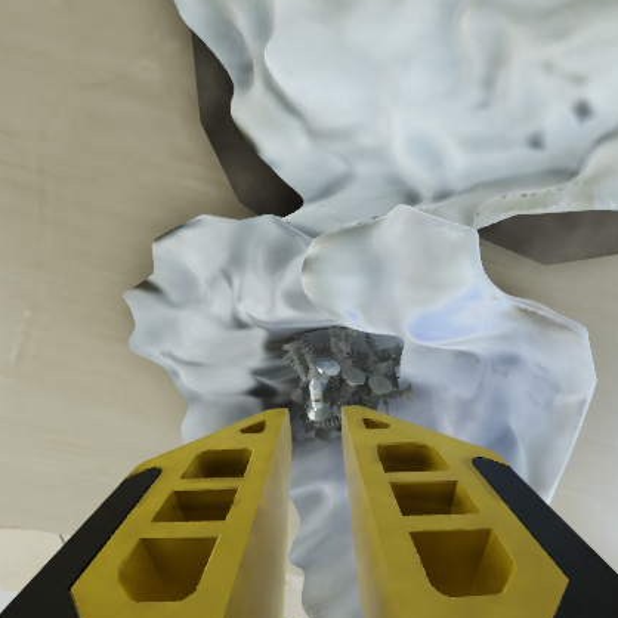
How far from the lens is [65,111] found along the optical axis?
104 mm

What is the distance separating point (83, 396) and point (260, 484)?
0.12 meters

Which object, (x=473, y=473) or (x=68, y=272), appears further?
(x=68, y=272)

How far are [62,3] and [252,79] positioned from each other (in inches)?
1.97

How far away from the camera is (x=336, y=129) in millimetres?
93

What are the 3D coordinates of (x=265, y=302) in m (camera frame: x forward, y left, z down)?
(0.088, 0.010, -0.001)

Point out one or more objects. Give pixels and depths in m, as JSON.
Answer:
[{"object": "silver screw", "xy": [314, 413], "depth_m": 0.111}]

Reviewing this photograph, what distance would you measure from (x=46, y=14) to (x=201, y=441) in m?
0.11

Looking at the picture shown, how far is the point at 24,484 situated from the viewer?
0.547 ft

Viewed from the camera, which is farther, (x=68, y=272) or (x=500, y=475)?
(x=68, y=272)

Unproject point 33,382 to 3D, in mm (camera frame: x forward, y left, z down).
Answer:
(143, 106, 28)

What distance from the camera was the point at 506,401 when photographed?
0.335ft

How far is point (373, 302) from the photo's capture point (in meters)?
0.07

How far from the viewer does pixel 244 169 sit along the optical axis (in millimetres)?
108

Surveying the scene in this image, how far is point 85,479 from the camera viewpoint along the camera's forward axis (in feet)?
0.54

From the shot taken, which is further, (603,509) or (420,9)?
(603,509)

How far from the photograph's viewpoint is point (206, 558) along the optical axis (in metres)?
0.05
